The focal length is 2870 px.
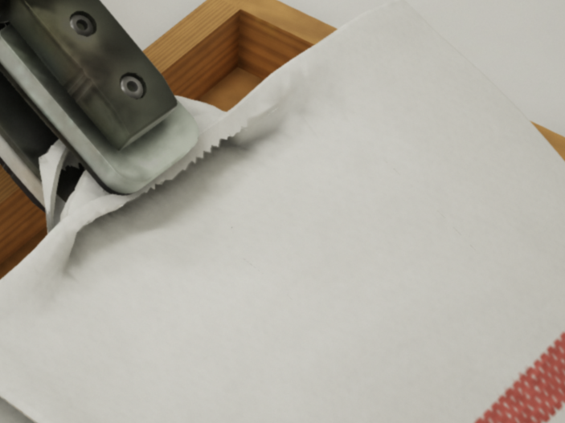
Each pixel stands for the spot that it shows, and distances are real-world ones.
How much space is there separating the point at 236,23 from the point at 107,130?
152 mm

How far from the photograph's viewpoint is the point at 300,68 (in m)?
0.540

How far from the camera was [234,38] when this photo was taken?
0.657 metres

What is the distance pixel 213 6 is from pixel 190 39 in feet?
0.044

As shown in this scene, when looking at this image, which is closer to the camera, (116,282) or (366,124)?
(116,282)

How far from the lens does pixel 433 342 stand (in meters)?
0.527

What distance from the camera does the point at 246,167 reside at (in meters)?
0.535

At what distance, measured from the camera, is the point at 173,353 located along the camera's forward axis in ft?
1.653

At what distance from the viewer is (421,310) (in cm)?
52.8

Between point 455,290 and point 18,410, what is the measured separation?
0.093m

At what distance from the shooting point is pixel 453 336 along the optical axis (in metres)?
0.530

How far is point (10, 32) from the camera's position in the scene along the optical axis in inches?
20.07

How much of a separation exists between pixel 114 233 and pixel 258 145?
0.037 m

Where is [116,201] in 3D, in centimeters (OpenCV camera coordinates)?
(-2.9, -0.2, 51.1)

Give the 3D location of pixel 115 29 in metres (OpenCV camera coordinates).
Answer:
(-0.030, -0.033, 0.512)

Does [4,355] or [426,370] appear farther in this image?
[426,370]

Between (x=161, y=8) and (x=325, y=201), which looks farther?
(x=161, y=8)

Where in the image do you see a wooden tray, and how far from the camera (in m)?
(279, 24), 0.650 m
